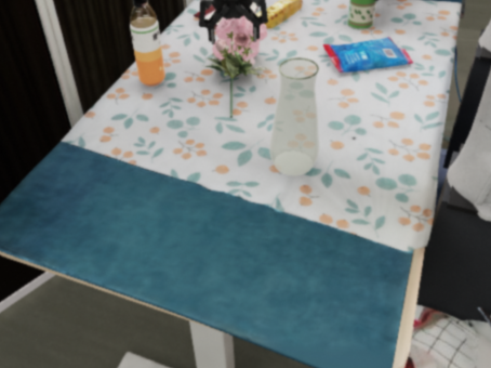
Could you tell me whether the vase would fit into a gap 0.06 m wide?
Answer:
No.
Could you figure out which of the blue snack bag and the golden snack packet is farther away?
Answer:
The golden snack packet.
Please, the length of the vase? Roughly is fine.
Answer:
0.2 m.
Do you think the pink roses or the vase is closer to the camera?
Answer:
The vase.
